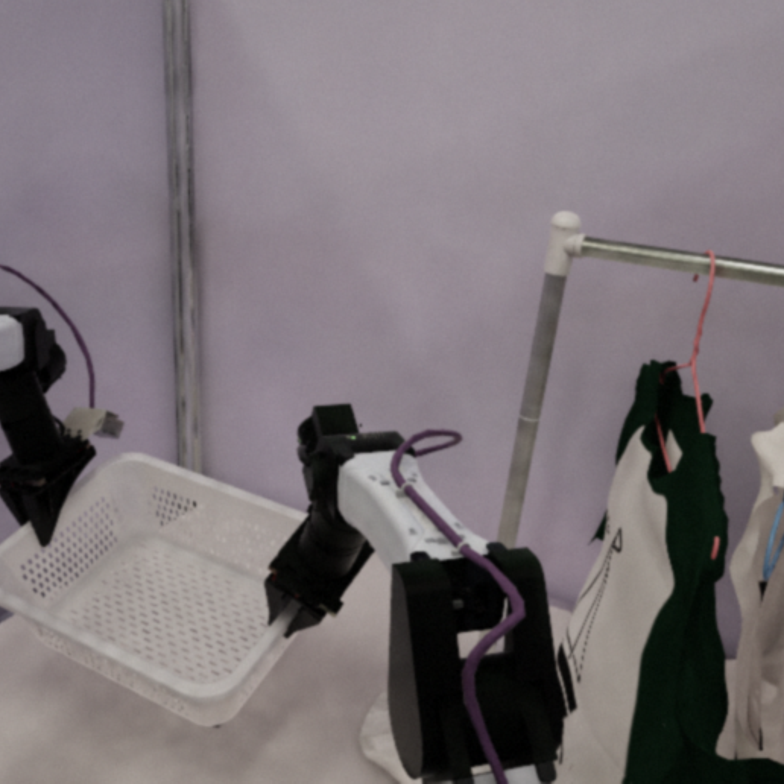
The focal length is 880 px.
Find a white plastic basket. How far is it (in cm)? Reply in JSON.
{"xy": [137, 500], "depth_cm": 114.6}
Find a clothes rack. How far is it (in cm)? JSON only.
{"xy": [547, 319], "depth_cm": 90.2}
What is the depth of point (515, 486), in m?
0.966
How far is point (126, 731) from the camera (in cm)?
96.7
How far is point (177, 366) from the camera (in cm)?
145.4
